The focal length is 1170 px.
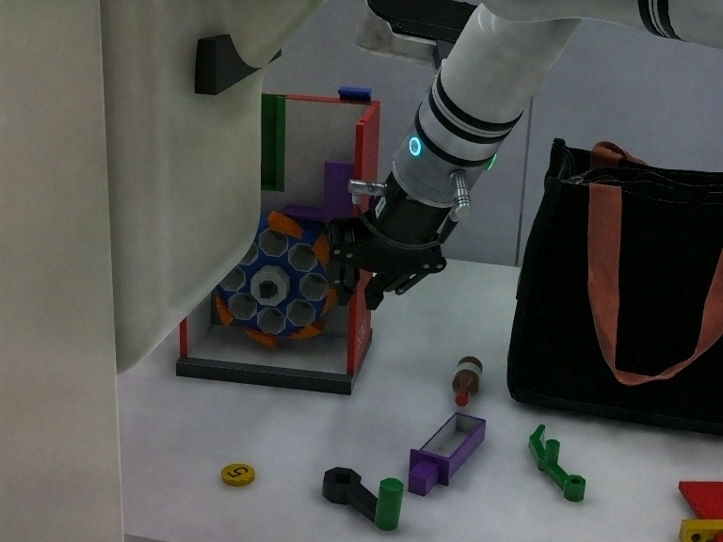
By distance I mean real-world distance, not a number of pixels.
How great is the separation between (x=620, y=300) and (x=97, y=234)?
59.3cm

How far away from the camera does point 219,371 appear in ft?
3.206

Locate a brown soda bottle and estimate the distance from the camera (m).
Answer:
(471, 385), 0.956 m

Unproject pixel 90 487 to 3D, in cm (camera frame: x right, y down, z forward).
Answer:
(-9.7, 7.7, 41.6)

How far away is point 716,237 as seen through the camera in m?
0.895

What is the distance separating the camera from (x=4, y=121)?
0.329 meters

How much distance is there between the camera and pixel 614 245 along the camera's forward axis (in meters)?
0.893

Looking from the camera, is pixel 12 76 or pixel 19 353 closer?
pixel 12 76

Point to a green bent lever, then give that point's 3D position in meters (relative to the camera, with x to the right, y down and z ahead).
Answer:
(568,485), at (0.145, 0.151, 0.822)

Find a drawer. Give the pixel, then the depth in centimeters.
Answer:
(433, 459), 83.6 centimeters

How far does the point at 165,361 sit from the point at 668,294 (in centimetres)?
42.7

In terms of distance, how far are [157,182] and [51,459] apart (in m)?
0.113

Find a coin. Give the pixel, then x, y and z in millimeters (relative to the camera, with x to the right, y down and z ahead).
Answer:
(232, 475), at (-91, 146, 831)

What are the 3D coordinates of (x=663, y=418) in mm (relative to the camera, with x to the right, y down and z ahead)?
(238, 116, 919)

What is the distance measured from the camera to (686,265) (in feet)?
2.927

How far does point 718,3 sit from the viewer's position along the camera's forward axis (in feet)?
1.803

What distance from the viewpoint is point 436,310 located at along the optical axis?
1144 millimetres

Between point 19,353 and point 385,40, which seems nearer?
point 19,353

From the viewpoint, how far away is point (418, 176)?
29.73 inches

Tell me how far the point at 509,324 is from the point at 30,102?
81.8 cm

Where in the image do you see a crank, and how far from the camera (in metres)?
[352,492], 0.802 metres

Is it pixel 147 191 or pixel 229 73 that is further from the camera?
pixel 229 73
